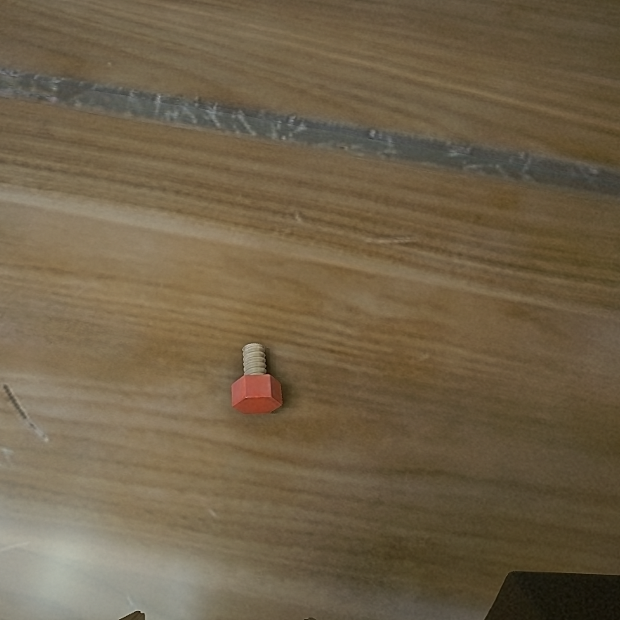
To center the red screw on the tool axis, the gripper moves 0.5 cm to the right and 0.9 cm up.
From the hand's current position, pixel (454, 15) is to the right.
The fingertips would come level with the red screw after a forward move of 11.2 cm.
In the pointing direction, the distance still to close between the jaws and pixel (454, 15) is 31.3 cm.
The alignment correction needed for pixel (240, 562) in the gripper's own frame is 0.3 cm to the right and 6.2 cm down.
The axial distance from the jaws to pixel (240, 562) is 8.3 cm.
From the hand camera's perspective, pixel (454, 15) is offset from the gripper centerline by 21.0 cm up.
